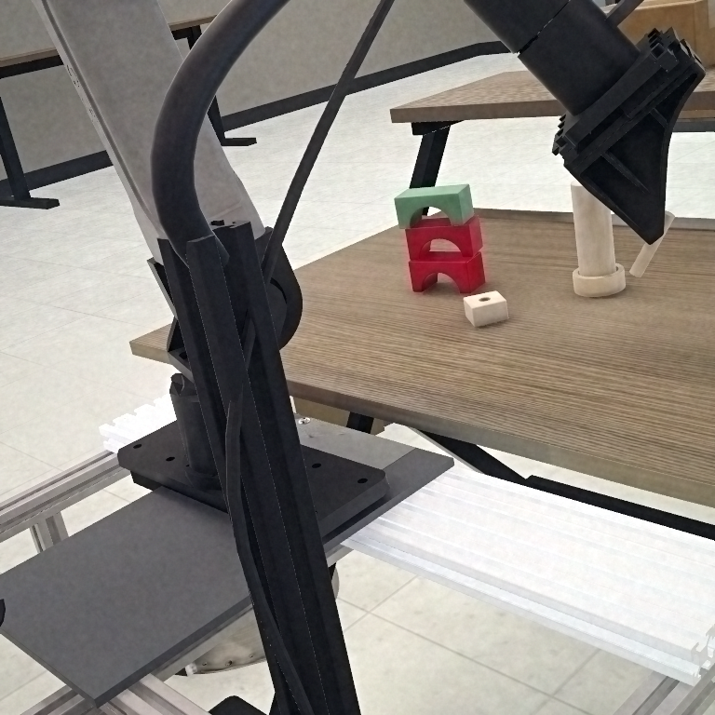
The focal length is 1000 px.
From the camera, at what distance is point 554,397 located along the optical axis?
65.5cm

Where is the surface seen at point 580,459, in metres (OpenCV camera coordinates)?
(0.130, 0.059, 0.581)

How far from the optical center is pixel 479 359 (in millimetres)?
737

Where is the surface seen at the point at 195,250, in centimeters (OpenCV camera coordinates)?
(-4.4, -2.9, 27.2)

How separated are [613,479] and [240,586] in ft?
0.714

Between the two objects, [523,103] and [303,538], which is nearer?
[303,538]

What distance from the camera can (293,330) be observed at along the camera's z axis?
22.99 inches

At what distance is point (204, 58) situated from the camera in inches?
10.70

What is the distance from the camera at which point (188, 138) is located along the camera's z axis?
267mm

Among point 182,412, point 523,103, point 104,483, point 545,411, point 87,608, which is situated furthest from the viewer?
point 523,103

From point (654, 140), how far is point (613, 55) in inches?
2.49

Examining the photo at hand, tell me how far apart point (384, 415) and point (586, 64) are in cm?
26.6

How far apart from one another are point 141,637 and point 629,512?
35.91 inches

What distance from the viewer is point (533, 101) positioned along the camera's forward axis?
98.8cm

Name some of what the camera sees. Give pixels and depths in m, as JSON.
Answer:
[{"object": "cube", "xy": [491, 304], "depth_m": 0.795}, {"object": "green arch block", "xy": [416, 197], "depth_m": 0.874}, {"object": "wooden ring", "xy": [598, 286], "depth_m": 0.810}, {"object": "red arch block", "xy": [468, 268], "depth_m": 0.873}, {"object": "thin wooden stick", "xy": [646, 256], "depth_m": 0.687}]

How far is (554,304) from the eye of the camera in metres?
0.817

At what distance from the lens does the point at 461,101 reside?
107.3 centimetres

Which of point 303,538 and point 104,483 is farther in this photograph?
point 104,483
